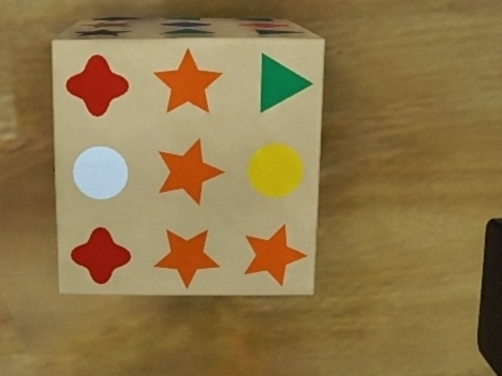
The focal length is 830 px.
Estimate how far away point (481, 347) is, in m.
0.12
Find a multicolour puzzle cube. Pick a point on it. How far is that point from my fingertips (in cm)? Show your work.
Where the fingertips would meet: at (194, 254), depth ≈ 13.7 cm
Multicolour puzzle cube: at (138, 186), depth ≈ 17.6 cm
Ahead = object depth - fingertip depth = 17.6 - 13.7 = 3.9 cm
Right of the fingertips ≈ -1.1 cm
Down from the fingertips ≈ -0.8 cm
Distance = √(ahead² + right² + down²) = √(3.9² + (-1.1)² + (-0.8)²) = 4.1 cm
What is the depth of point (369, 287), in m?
0.24
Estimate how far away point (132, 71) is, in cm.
17.1
